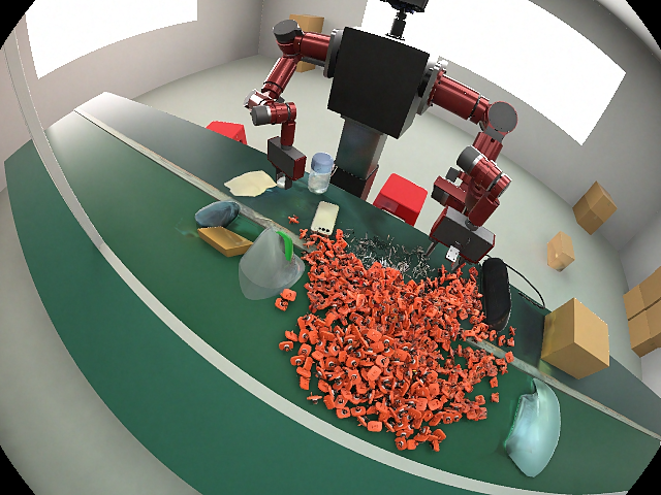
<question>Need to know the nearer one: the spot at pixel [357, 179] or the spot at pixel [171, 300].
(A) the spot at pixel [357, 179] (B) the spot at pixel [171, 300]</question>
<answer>(B)</answer>
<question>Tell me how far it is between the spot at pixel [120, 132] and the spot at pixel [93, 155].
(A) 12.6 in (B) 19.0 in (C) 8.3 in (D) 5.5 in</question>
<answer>(C)</answer>
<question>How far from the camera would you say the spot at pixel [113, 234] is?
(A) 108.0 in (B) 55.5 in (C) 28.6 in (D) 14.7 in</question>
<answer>(C)</answer>
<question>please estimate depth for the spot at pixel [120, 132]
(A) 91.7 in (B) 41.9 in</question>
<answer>(B)</answer>
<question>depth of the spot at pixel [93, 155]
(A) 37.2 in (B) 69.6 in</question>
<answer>(A)</answer>
